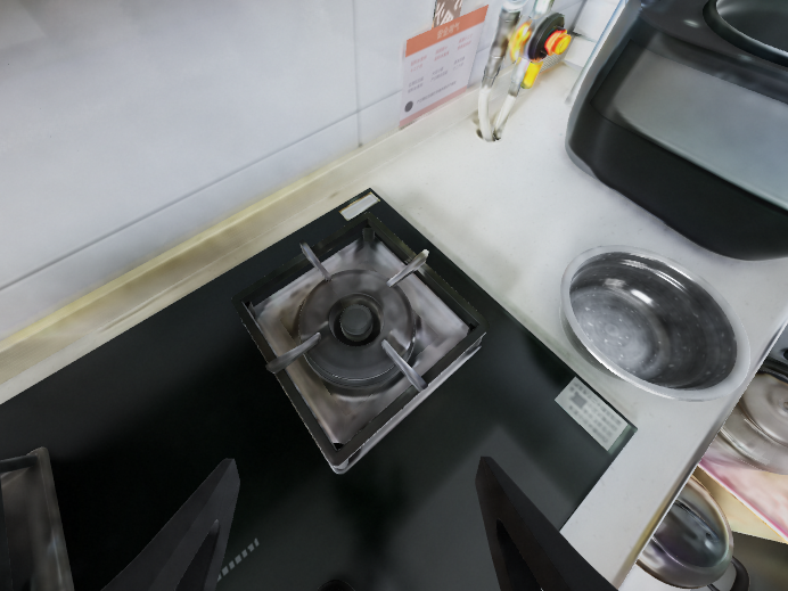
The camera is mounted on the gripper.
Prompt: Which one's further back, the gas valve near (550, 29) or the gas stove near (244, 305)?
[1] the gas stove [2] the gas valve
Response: 2

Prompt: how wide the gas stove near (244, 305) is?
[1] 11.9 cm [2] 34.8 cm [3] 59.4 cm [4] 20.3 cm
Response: 4

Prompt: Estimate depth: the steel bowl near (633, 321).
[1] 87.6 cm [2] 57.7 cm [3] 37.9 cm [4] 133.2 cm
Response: 3

